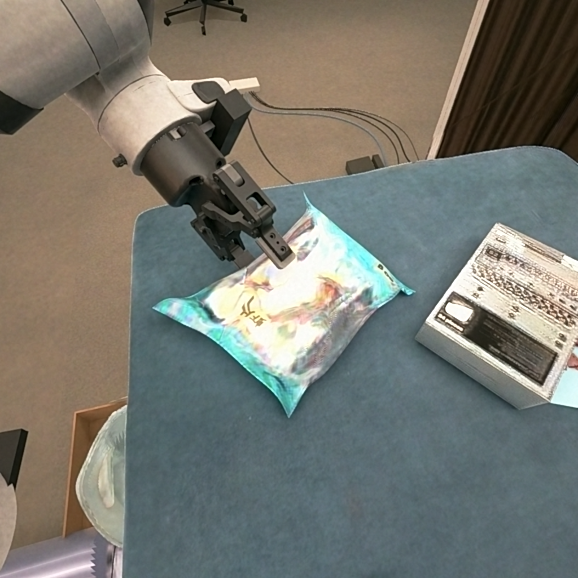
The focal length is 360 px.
- does the camera sit more than 80 centimeters from pixel x=425, y=419
Write 1 for yes and 0 for no.
= 0
- I'd like to know which is nearer the camera: pixel x=186, y=388 or pixel x=114, y=451.
= pixel x=186, y=388
- What's the depth of the white cardboard box at x=493, y=312 in this frame, in centimeters?
= 36.5
- Give the depth of pixel x=300, y=213 relative to the camera. Report lengths in centimeters.
= 52.3
- As seen in the photo, which lies farther from the camera: pixel x=250, y=523 or pixel x=301, y=256?
= pixel x=301, y=256
- Would you say pixel x=574, y=270 sits under 91 centimeters away from the camera? Write 1 for yes and 0 for no.
= 1
- Pixel x=114, y=451 and the white cardboard box at x=493, y=312: distance, in centimeters?
= 59.7
- Calculate the distance from pixel x=301, y=256 to pixel x=574, y=270. Report lengths in centimeters.
= 30.0
